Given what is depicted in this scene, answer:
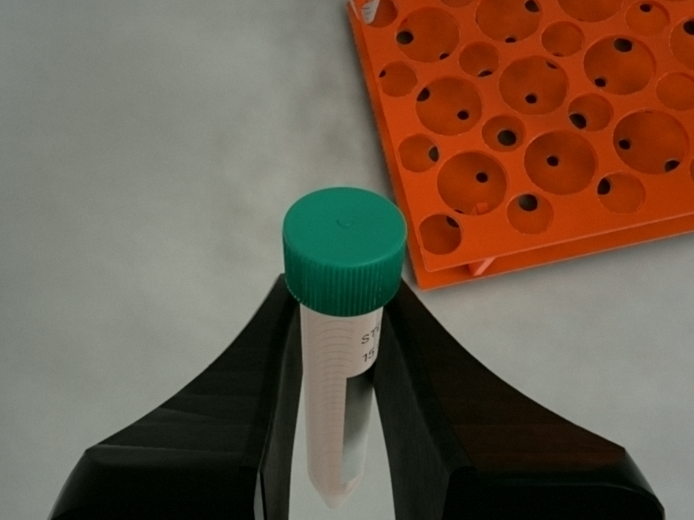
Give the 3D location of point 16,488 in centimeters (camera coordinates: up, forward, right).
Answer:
(-11.5, 25.9, -16.6)

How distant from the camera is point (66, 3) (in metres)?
0.32

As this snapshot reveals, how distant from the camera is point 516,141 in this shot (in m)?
0.27

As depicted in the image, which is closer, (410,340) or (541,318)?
(410,340)

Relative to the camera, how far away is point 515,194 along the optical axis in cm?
21.4

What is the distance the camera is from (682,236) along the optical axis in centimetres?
26.2

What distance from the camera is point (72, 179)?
29.4 centimetres

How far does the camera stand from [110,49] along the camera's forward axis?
1.022 ft

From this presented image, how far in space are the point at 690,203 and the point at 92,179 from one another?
29.3cm

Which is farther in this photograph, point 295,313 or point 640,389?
point 640,389

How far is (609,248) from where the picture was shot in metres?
0.26

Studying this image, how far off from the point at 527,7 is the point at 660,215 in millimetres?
155

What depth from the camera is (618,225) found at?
20.8 centimetres

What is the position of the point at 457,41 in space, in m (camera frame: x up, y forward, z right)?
(0.120, 0.286, 0.060)

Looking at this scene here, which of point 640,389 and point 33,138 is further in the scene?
point 33,138

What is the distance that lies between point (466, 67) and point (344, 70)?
2.66 inches

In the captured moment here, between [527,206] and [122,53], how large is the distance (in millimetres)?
253
